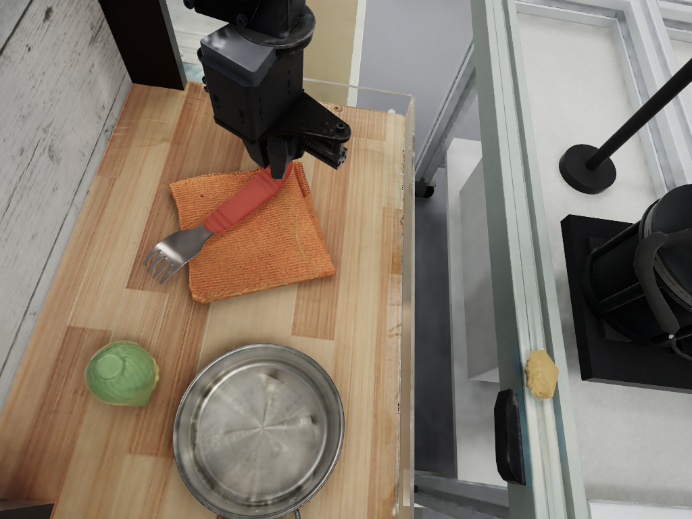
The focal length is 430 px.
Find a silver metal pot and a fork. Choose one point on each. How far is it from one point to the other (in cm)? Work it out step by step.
Silver metal pot: at (257, 422), depth ≈ 27.3 cm
Fork: at (182, 241), depth ≈ 30.1 cm
Offset across the image ≈ 13.0 cm
Depth offset = 30.1 - 27.3 = 2.8 cm
Straight-line distance = sqrt(offset across the image^2 + depth offset^2) = sqrt(13.0^2 + 2.8^2) = 13.3 cm
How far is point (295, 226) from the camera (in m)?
0.325
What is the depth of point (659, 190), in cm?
45.9
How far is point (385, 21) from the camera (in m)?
1.217
